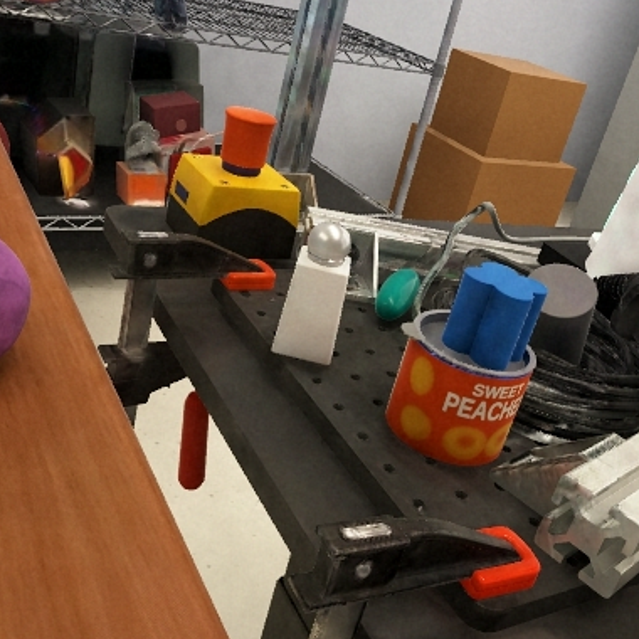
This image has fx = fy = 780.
longest dimension the white salt shaker at pixel column 315, row 288
Answer in millimetres.
Answer:
82
Planning a pinch grasp: is the blue flower-shaped block at pixel column 508, row 318 narrower than the 100 mm finger gap? (yes/no)
Answer:
yes
open gripper how much for the white salt shaker at pixel column 315, row 288 (millimetres)?
Answer:
30
Between the clamp at pixel column 132, row 362 and the yellow emergency stop box at pixel column 205, row 204, how far is it (millimetres)?
Answer:
126
Ranking the blue flower-shaped block at pixel column 508, row 318 and the yellow emergency stop box at pixel column 205, row 204 by distance from the camera, which comes out farther?
Answer:
yellow emergency stop box
